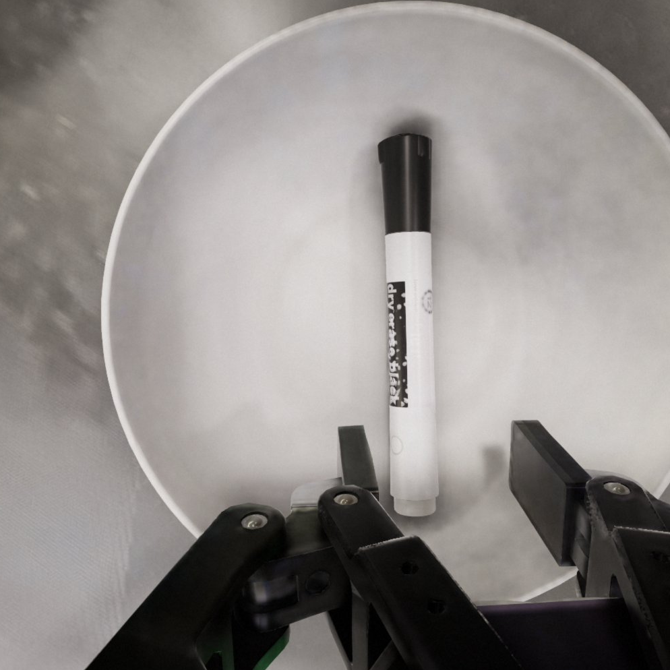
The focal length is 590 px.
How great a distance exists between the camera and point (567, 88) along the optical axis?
0.559ft

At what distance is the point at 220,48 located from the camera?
0.222 m

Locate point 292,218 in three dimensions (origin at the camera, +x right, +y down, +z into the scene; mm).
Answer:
(-15, -43, 217)

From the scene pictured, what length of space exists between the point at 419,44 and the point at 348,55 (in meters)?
0.021

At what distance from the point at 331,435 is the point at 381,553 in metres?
0.127

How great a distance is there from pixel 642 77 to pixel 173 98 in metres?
0.180

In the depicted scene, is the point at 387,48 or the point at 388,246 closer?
the point at 387,48

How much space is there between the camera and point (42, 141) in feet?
0.729

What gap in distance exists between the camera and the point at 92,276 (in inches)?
8.89

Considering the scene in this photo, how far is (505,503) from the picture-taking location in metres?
0.202

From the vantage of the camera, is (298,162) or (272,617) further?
(298,162)

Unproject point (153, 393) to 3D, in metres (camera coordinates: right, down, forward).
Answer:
(-0.055, 0.018, 0.179)

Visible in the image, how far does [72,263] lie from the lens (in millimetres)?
225

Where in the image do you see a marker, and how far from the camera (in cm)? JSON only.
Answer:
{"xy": [406, 287], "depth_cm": 19.6}

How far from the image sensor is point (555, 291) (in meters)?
0.215

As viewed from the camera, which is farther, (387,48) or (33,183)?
(33,183)

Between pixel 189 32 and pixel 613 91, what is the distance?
15.1cm

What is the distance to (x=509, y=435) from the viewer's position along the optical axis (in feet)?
0.712
